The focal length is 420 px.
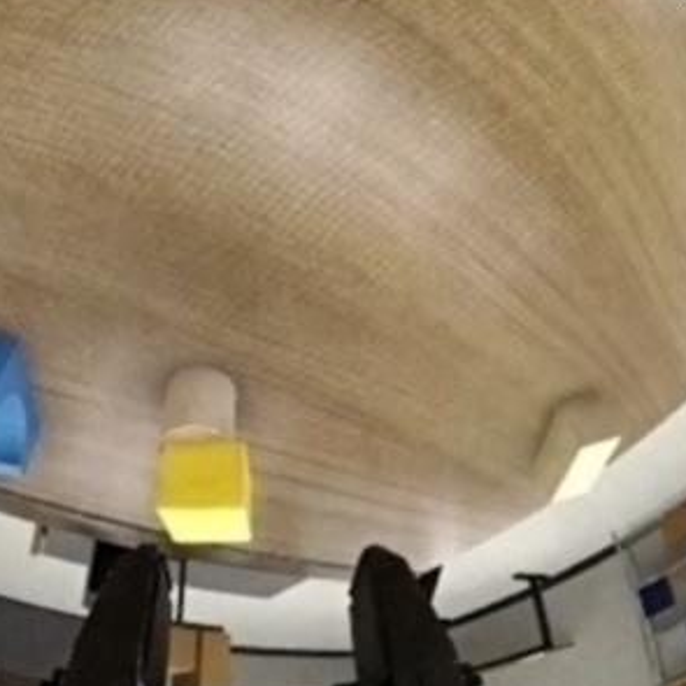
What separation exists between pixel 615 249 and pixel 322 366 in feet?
0.442

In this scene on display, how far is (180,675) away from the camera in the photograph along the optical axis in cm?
121.0

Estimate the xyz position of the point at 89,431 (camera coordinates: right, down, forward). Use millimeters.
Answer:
(-120, 40, 172)

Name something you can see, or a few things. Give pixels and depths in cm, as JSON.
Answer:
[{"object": "wooden block", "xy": [591, 431], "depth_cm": 19.5}, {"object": "wooden cylinder", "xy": [205, 408], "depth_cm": 14.4}]

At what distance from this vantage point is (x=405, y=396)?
19.0cm

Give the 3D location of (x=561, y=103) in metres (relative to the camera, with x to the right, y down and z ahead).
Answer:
(0.074, -0.079, 0.112)

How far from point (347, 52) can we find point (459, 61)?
3.2cm

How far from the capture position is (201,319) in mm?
145

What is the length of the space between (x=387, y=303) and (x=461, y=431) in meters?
0.096

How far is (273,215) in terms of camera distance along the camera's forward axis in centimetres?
12.6

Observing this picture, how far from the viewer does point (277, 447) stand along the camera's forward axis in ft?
0.658

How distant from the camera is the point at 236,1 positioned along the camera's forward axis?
0.083m

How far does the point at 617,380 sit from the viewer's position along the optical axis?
20.8cm

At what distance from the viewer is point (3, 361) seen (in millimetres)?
119

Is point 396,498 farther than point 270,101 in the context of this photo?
Yes

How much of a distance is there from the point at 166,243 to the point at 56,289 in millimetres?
45

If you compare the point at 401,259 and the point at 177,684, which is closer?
the point at 401,259

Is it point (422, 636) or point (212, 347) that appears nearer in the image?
point (422, 636)
